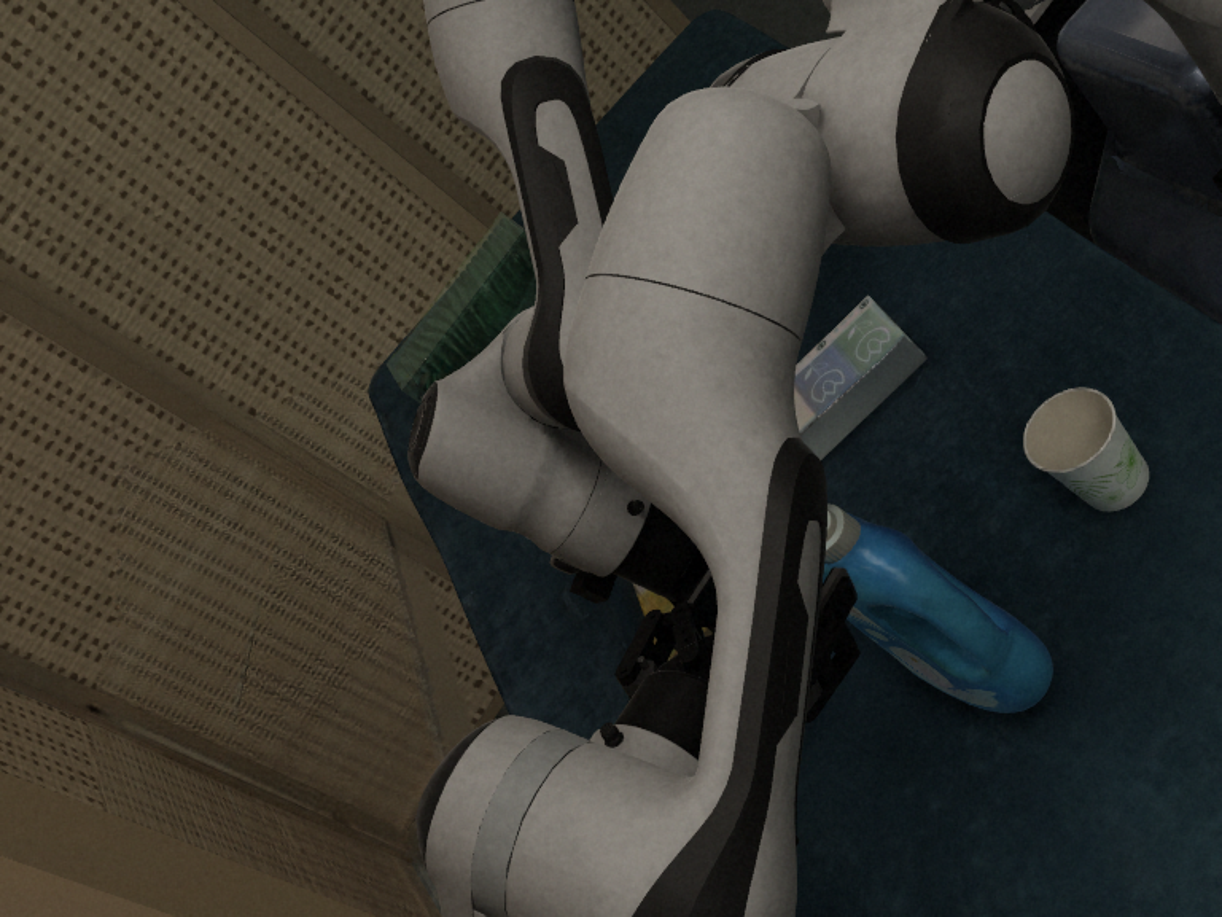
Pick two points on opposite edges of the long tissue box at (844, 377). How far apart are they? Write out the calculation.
Physical size ≈ 8.2 cm
Edges: (815, 347), (874, 408)
Apparent size = √((874 - 815)² + (408 - 347)²) = 85 px
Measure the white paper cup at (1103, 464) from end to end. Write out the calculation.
Physical size ≈ 10.1 cm
Edges: (1042, 403), (1137, 498)
Apparent size = √((1137 - 1042)² + (498 - 403)²) = 134 px
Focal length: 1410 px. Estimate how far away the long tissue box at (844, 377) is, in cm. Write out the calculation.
Distance from the camera = focal length · physical size / apparent size = 1410 · 8.2 / 85 = 136.0 cm
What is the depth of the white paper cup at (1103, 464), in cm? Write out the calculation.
Distance from the camera = focal length · physical size / apparent size = 1410 · 10.1 / 134 = 106.3 cm
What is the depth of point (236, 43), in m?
2.06
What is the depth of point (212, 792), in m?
2.23
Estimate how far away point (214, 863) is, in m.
0.46
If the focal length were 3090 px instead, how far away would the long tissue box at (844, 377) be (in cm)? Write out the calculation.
Distance from the camera = focal length · physical size / apparent size = 3090 · 8.2 / 85 = 298.1 cm
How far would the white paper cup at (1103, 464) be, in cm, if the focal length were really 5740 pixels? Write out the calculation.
Distance from the camera = focal length · physical size / apparent size = 5740 · 10.1 / 134 = 432.6 cm
